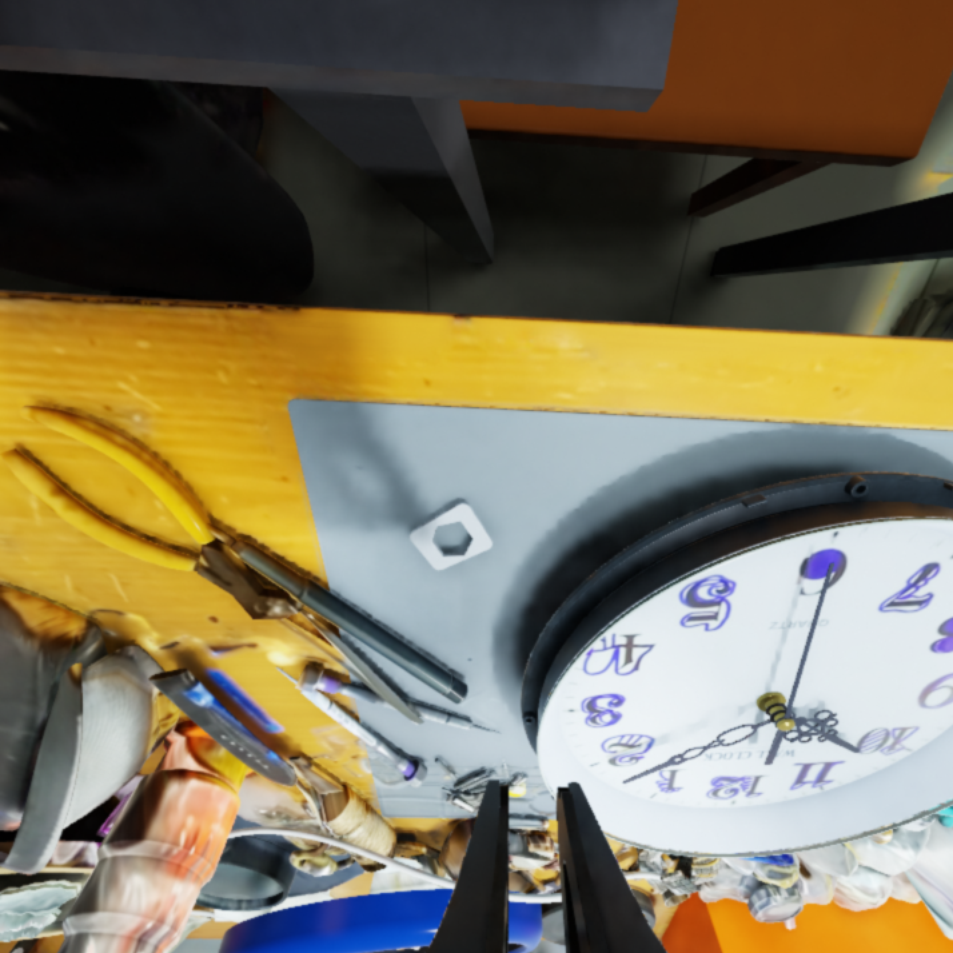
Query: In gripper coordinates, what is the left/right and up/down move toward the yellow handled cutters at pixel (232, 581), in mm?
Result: Move 130 mm left and 17 mm up.
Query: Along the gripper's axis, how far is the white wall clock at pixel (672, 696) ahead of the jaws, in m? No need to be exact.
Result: About 0.05 m.
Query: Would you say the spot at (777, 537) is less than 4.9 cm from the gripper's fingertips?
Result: no
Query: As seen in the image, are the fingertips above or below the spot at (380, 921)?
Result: In the image, the fingertips are above the spot at (380, 921).
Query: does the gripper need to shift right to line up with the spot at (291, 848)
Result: no
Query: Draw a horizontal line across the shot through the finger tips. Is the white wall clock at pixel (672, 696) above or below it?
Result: In the shot, the white wall clock at pixel (672, 696) is above the finger tips.
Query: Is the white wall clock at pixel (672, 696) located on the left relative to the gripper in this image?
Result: no
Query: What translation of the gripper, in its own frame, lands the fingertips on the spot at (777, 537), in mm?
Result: Move 79 mm right, 54 mm up and 40 mm forward.
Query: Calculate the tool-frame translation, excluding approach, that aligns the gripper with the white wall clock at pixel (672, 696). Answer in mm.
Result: It's 59 mm right and 19 mm down.
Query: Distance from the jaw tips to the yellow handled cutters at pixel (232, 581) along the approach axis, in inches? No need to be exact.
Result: About 3 in, forward only.
